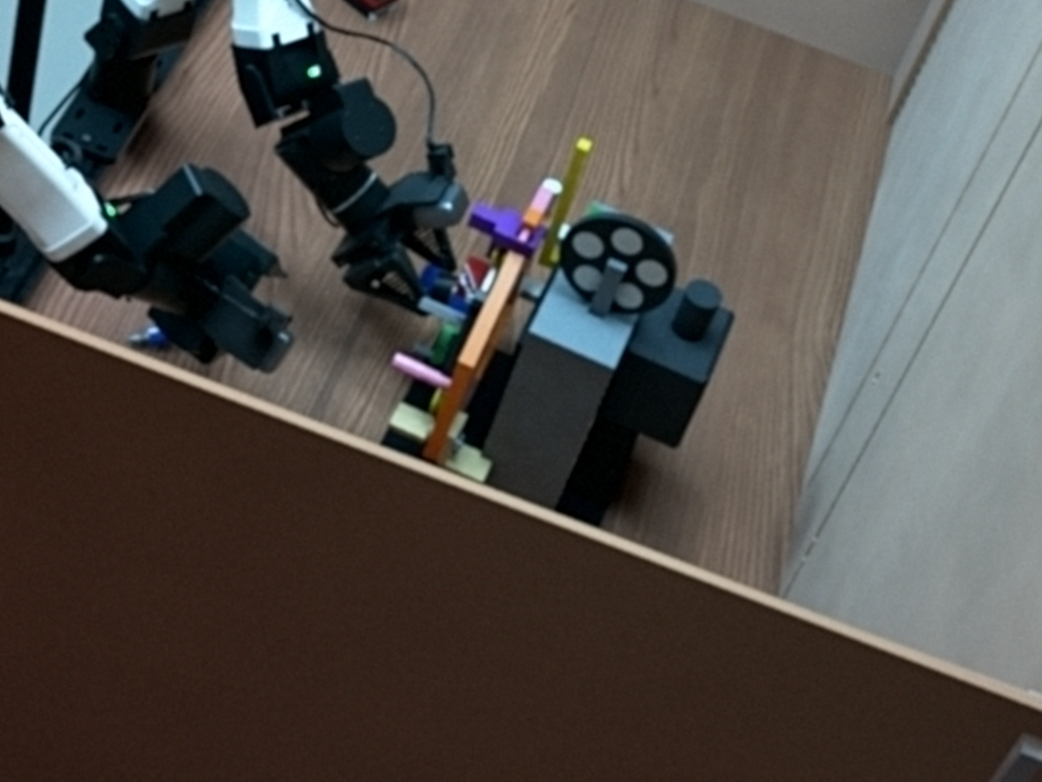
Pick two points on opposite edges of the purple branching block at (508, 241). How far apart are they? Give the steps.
Real size ≈ 6.6 cm
Endpoints: (467, 223), (534, 253)
Apparent size = √((534 - 467)² + (253 - 223)²) = 73 px
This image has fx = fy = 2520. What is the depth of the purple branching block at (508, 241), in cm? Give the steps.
Depth = focal length × real size / apparent size = 2520 × 6.6 / 73 = 227.8 cm
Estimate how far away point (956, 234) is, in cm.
208.2
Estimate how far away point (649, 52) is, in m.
2.85
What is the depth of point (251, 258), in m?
2.18
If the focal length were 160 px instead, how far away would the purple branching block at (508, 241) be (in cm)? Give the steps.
Depth = focal length × real size / apparent size = 160 × 6.6 / 73 = 14.5 cm
